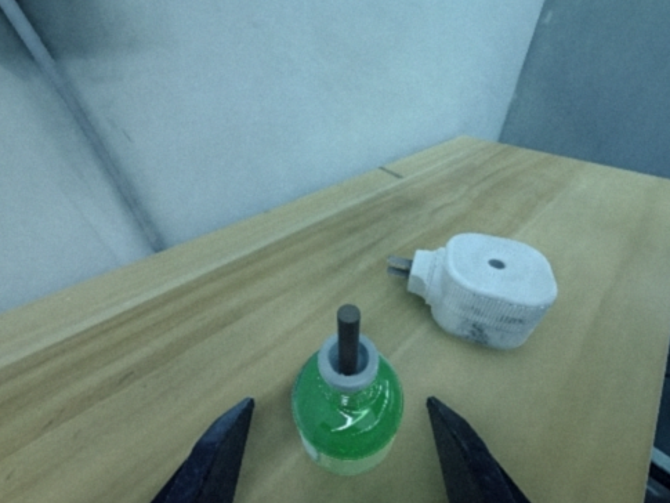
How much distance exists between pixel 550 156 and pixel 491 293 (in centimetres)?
39.7

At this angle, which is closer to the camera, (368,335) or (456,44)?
(368,335)

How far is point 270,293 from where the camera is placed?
0.613 feet

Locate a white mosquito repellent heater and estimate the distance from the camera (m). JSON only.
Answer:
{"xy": [471, 268], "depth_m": 0.141}

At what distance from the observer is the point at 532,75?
1.773 feet

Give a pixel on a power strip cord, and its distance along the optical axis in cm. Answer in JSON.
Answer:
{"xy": [20, 26], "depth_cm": 13.2}

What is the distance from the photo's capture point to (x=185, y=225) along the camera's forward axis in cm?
24.6

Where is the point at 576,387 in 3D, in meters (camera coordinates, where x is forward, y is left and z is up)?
(0.132, -0.122, -0.069)

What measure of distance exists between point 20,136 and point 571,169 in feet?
1.78

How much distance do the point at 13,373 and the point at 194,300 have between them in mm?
90

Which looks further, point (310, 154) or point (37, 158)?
point (310, 154)

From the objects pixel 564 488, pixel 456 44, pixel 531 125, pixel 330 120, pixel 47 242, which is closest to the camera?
pixel 564 488

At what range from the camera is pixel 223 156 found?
0.24 m

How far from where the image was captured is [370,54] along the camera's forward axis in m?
0.29

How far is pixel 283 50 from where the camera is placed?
0.23 m

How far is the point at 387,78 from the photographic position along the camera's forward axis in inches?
12.66

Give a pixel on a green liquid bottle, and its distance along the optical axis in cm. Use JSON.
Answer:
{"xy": [366, 405], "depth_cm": 9.5}

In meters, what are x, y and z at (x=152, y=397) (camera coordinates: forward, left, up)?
(0.134, 0.090, -0.072)

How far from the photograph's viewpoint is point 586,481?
10.4cm

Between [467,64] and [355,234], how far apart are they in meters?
0.38
